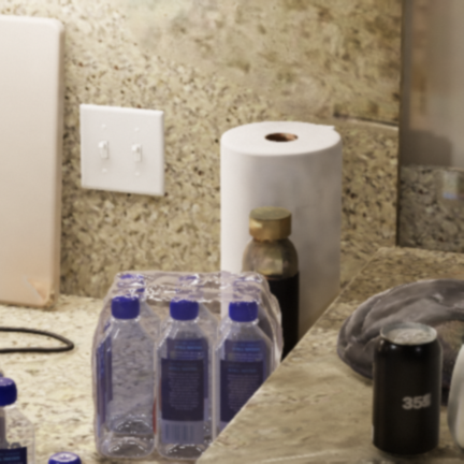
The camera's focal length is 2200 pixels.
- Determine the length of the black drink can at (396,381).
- Looks like 0.13m.
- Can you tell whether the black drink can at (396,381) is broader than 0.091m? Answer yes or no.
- No
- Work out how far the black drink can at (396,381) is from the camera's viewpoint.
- Somewhere near 2.11m.
